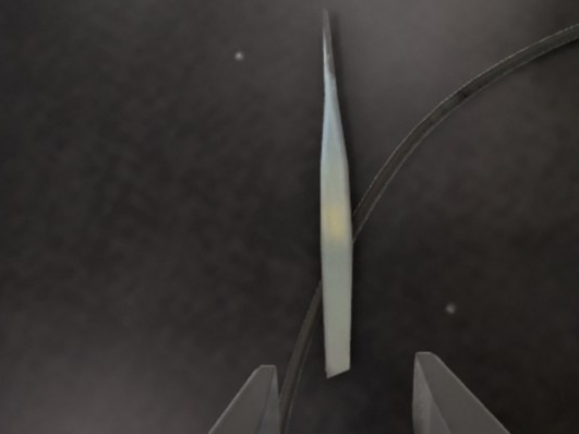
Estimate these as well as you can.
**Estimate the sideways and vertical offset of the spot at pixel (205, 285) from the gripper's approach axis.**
3.6 centimetres left / 2.3 centimetres down

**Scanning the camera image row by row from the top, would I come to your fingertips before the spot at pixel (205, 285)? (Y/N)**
N

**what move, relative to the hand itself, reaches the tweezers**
0.2 centimetres left / 0.2 centimetres up / 7.5 centimetres forward

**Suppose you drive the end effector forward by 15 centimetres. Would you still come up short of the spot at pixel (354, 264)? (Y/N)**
N

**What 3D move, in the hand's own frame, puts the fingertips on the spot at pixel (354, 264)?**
0.5 centimetres right / 1.9 centimetres down / 6.7 centimetres forward

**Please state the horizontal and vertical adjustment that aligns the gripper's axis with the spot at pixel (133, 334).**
5.5 centimetres left / 3.4 centimetres down

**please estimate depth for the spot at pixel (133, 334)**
17.8 centimetres

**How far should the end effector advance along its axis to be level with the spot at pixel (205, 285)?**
6.4 centimetres

